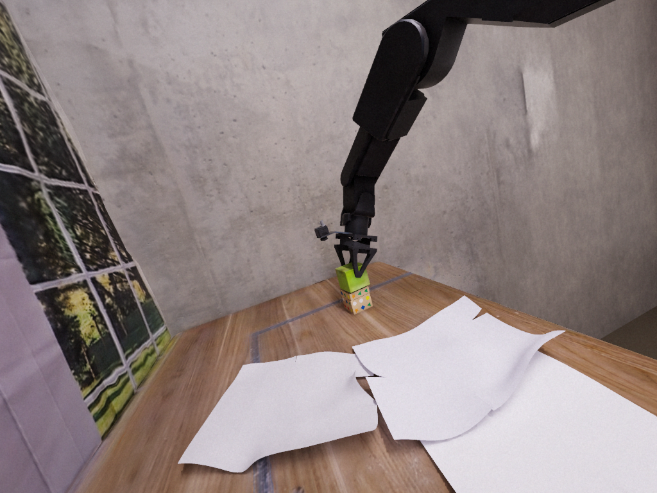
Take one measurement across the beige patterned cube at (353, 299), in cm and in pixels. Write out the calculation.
Actual span ≈ 7.3 cm
Edges: (343, 302), (370, 296)
Span in the image = √((370 − 343)² + (302 − 296)²) = 28 px
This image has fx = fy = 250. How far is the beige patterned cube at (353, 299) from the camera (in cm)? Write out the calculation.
Distance = focal length × actual span ÷ span in the image = 250 × 7.3 ÷ 28 = 65.2 cm
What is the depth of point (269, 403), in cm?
40.1
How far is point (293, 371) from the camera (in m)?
0.456
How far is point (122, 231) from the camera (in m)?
0.745
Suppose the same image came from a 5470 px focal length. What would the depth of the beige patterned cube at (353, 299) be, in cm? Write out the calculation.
Distance = focal length × actual span ÷ span in the image = 5470 × 7.3 ÷ 28 = 1426.1 cm
